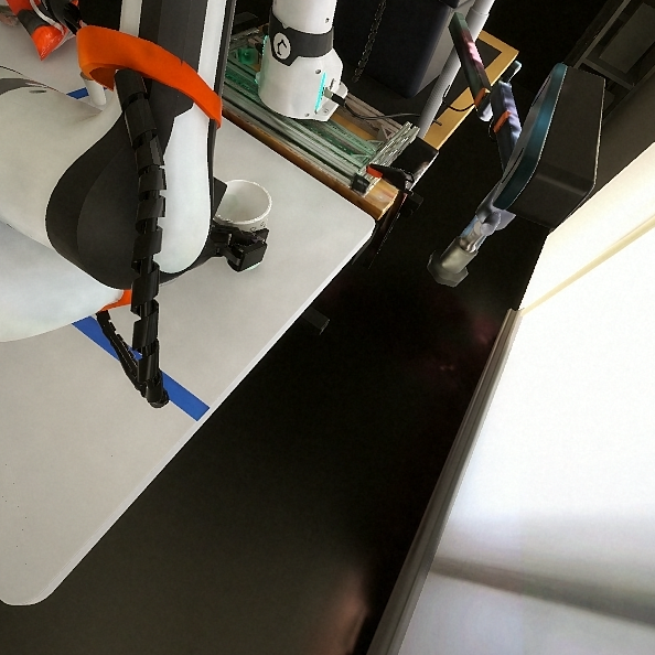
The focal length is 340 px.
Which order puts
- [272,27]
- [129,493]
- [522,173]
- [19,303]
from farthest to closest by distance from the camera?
[272,27] → [129,493] → [19,303] → [522,173]

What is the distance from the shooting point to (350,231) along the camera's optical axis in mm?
684

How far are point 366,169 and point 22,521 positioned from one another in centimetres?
76.0

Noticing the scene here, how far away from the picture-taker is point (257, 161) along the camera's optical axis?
71.4cm

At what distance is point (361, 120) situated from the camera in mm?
846

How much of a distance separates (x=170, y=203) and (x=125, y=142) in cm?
3.4

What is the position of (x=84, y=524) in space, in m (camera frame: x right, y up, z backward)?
(-0.266, -0.215, -0.362)

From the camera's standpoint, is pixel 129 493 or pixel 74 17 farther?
pixel 129 493

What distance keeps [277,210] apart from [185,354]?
33.7 centimetres

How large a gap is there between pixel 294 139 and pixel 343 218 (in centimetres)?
20.6

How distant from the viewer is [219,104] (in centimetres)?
21.6

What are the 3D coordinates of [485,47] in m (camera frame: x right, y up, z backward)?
(0.572, 1.015, -1.277)

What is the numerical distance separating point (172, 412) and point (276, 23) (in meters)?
0.683

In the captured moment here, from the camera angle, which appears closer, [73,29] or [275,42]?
[73,29]

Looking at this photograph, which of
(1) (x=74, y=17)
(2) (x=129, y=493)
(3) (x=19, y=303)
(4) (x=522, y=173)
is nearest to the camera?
(4) (x=522, y=173)

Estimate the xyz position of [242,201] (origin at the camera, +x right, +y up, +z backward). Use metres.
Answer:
(-0.129, 0.189, -0.514)

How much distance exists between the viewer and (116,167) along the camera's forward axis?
0.571 ft

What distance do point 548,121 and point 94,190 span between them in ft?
0.798

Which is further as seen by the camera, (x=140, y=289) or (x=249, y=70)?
(x=249, y=70)

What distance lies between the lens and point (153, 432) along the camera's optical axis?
42.2 centimetres

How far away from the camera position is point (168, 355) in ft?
1.554

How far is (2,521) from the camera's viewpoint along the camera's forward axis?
34.6 centimetres

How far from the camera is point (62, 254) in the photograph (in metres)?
0.203
